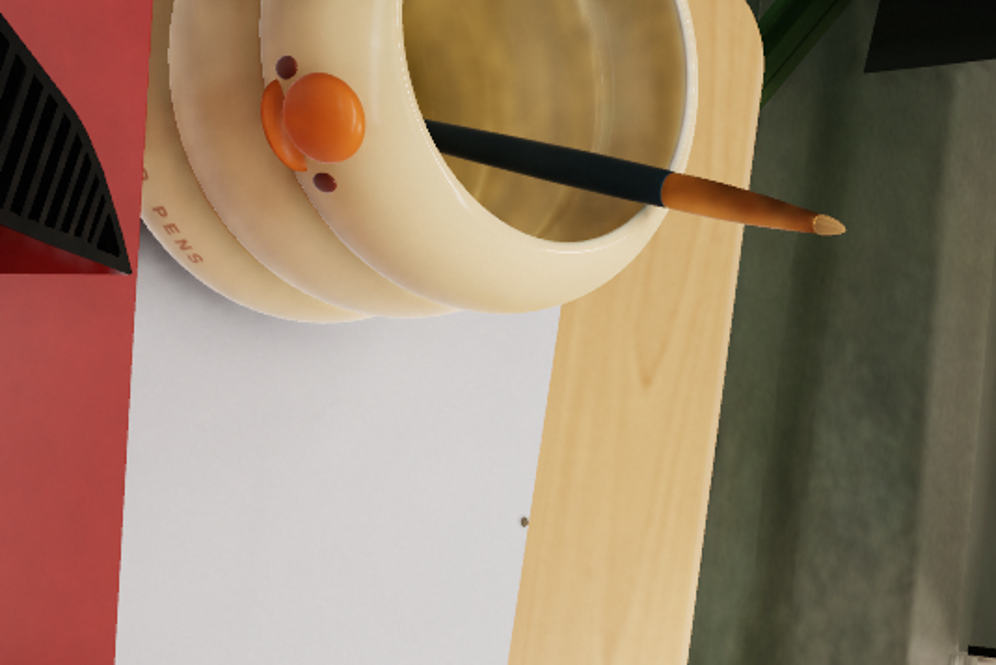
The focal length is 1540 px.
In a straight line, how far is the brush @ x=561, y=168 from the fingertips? 16.9 cm, roughly.
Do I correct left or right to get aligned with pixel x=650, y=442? Hmm, right.
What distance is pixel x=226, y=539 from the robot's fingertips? About 19.0 cm straight-line.
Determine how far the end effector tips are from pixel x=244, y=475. Estimated at 19.2 cm.
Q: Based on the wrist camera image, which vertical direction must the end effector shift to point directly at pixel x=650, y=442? Move the hand up.
